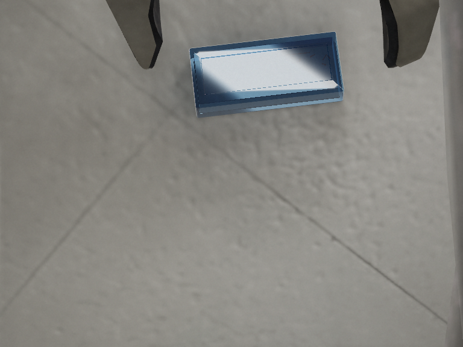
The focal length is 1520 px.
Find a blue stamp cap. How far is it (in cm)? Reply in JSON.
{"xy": [232, 68], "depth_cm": 49.4}
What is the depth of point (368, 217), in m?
0.489
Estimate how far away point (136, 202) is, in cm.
49.3
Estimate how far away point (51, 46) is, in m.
0.509
